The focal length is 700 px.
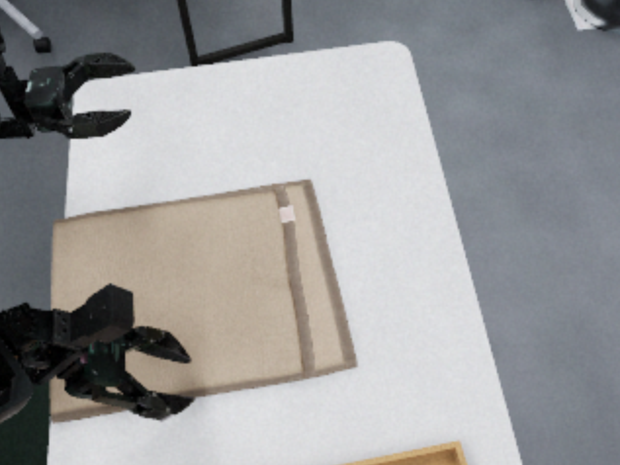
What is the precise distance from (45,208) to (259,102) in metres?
1.155

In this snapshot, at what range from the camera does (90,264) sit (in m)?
1.041

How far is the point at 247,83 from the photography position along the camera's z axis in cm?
124.5

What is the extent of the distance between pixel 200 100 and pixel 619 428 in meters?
1.249

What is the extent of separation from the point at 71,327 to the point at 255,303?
0.316 m

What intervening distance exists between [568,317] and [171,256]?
1.213m

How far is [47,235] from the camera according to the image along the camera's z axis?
205.1 cm

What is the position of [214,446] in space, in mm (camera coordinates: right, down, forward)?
(-125, 278, 883)

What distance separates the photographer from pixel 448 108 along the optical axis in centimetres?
228.6

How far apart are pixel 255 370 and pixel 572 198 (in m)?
1.433

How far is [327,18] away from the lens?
8.355ft

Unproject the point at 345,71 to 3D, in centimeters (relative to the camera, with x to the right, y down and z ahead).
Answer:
(5.9, -27.8, 124.9)

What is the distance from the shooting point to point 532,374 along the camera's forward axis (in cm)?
176.8

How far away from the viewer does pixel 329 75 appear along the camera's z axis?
1.246 metres

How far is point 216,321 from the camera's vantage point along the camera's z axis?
980 mm

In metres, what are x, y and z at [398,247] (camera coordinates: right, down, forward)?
(0.128, 0.023, 1.043)

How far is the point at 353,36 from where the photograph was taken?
2491mm
